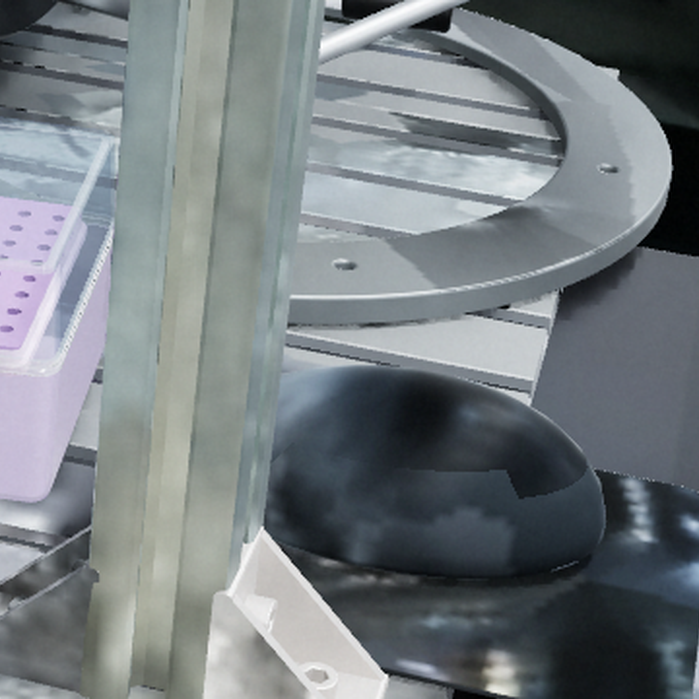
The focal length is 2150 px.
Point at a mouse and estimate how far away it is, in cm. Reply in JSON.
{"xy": [375, 501], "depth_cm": 49.0}
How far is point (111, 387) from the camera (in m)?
0.42
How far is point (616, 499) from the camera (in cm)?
53.6
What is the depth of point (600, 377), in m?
0.63
